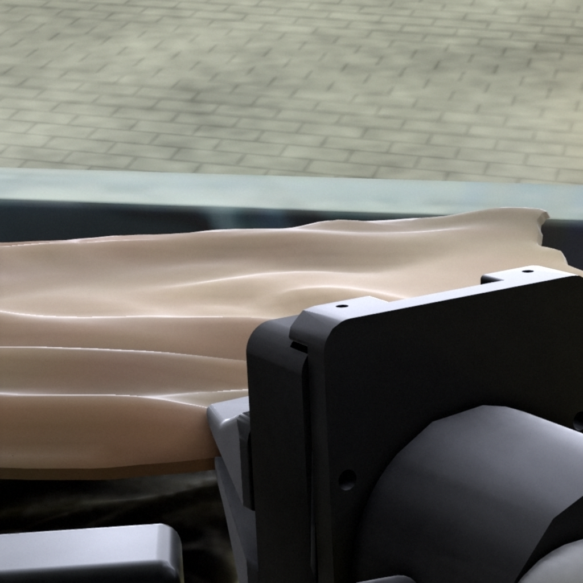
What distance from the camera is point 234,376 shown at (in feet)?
1.440

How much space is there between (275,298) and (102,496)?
0.092 m

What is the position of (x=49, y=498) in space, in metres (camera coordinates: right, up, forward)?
(-0.083, -0.071, 0.529)

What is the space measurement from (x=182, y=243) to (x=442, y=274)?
4.47 inches

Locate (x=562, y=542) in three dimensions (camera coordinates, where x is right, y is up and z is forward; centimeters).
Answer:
(4.6, -4.2, 25.7)

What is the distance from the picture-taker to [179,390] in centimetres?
43.1

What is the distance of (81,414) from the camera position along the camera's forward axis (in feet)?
1.292

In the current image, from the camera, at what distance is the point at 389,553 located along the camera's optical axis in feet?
0.926

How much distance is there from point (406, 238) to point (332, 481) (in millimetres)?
311

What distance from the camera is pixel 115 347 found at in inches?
19.11

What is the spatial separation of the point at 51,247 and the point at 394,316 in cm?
35.0

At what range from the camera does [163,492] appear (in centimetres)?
54.1

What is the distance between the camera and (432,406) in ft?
0.970

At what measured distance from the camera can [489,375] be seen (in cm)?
30.2

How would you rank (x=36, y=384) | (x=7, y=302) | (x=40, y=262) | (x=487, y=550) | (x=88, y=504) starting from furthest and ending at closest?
(x=40, y=262) > (x=7, y=302) > (x=88, y=504) > (x=36, y=384) > (x=487, y=550)

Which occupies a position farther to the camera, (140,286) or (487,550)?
(140,286)

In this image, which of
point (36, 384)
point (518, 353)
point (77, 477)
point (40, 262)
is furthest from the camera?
point (40, 262)

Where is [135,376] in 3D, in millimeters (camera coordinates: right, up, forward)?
(-45, -24, 438)

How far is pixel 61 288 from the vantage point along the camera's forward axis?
571mm

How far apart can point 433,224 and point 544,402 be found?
1.042 feet

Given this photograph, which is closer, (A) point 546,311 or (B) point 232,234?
(A) point 546,311

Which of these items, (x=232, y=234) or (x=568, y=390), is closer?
(x=568, y=390)
